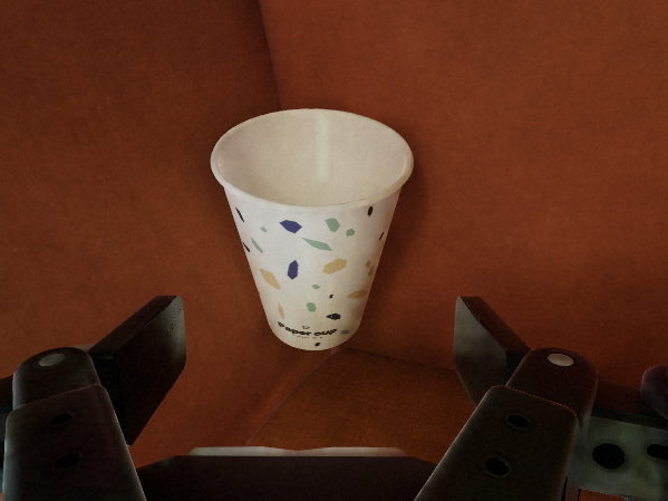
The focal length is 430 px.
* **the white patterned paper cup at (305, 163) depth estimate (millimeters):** 237
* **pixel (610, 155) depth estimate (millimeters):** 167
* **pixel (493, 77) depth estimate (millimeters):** 177
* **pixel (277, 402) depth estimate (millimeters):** 288
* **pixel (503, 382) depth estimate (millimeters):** 87
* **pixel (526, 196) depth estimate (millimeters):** 191
